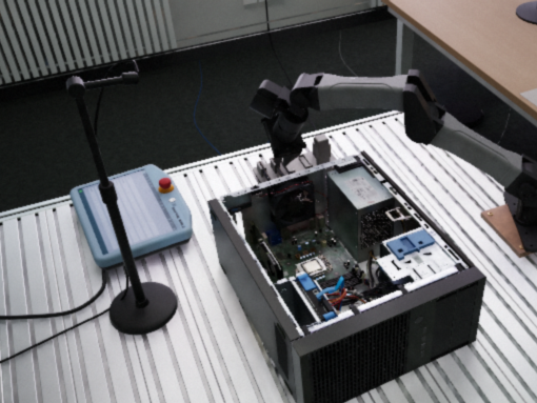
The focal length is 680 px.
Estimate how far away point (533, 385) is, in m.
1.21
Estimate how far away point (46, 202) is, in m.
1.64
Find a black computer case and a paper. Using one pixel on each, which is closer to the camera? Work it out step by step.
Black computer case: pixel (410, 306), depth ≈ 112.5 cm
Paper: pixel (534, 96), depth ≈ 205.7 cm
Depths: 112.5 < 205.7
Closer: black computer case
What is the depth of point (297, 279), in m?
1.20
